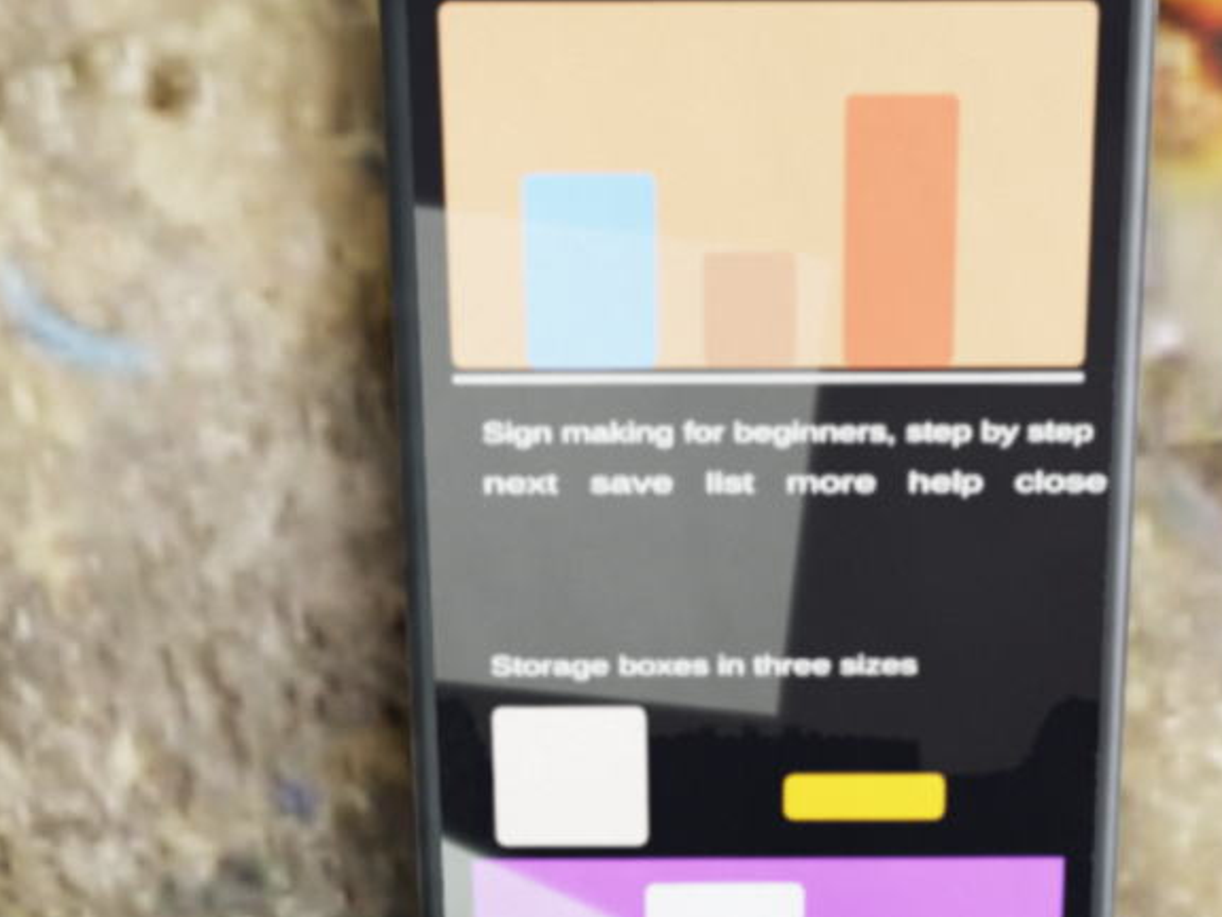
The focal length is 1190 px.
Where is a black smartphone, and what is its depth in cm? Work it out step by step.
Position in the image: (898, 364)
Opposite edges: (405, 609), (1128, 609)
Size in pixels = 1128 − 405 = 723 px
True size ≈ 8.1 cm
Distance from the camera = focal length × true size / size in pixels = 1190 × 8.1 / 723 = 13.3 cm
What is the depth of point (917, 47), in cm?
12.3
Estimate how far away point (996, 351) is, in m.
0.13
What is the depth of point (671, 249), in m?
0.13
